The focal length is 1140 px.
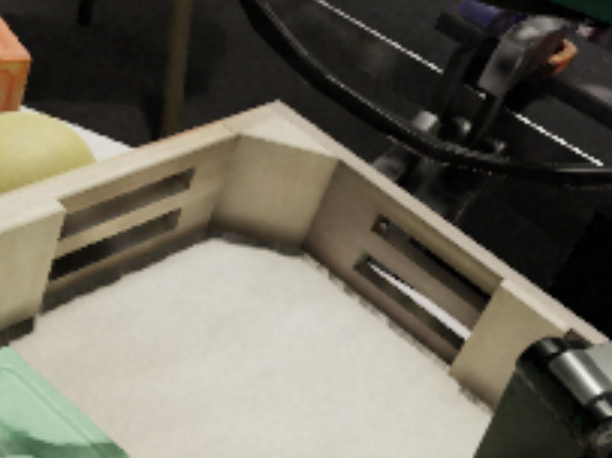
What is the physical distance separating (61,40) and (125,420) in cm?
178.5

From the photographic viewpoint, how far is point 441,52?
25.75 inches

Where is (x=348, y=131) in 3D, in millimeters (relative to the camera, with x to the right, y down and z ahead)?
(78, -183, 2160)

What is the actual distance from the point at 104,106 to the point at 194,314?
1.560 meters

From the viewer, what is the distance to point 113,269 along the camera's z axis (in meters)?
0.431

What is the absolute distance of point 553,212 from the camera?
2.180m

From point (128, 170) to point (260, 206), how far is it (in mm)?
82

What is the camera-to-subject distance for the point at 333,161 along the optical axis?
18.08 inches

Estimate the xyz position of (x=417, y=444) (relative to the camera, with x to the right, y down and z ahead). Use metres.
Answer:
(0.040, 0.078, 0.413)

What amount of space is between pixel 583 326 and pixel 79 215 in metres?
0.187

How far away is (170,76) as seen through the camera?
1787mm

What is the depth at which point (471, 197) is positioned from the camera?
2.041ft

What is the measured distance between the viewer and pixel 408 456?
1.334 ft

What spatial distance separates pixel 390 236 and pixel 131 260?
104 mm

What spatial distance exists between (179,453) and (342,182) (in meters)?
0.142

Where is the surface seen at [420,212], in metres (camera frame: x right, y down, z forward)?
(0.044, -0.006, 0.447)

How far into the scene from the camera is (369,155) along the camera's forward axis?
2115mm

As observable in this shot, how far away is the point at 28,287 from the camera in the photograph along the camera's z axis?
383 millimetres
